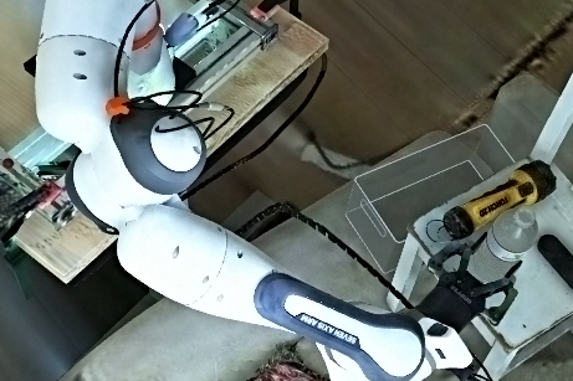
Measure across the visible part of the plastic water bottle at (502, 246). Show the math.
Actual size: about 6.1 cm
Endpoints: (487, 235), (520, 259)
Size in the image = sqrt((520 - 487)^2 + (259 - 235)^2) = 41 px
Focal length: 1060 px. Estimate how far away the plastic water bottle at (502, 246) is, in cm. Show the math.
Distance from the camera = focal length * actual size / size in the image = 1060 * 6.1 / 41 = 157.7 cm
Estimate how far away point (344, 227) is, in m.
1.971
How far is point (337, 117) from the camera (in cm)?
266.2
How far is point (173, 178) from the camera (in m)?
1.232
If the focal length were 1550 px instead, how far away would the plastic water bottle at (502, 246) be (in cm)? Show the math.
Distance from the camera = focal length * actual size / size in the image = 1550 * 6.1 / 41 = 230.6 cm
